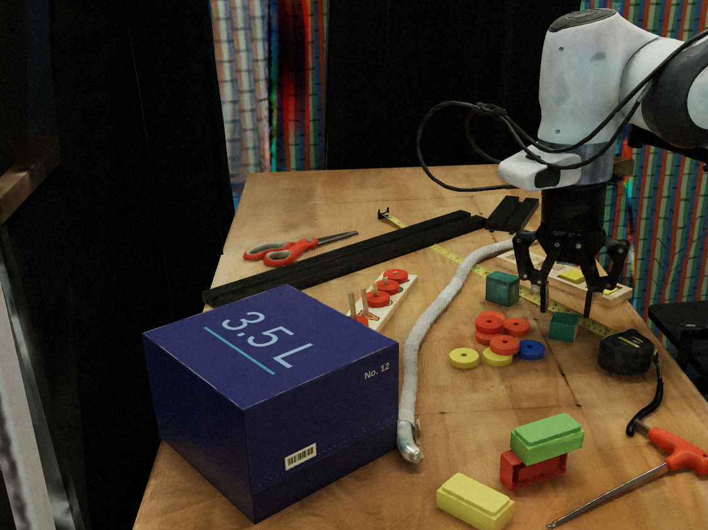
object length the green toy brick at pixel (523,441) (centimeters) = 6.8
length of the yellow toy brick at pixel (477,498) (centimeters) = 6.8
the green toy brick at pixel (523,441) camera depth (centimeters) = 72.2
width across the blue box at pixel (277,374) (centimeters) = 24.0
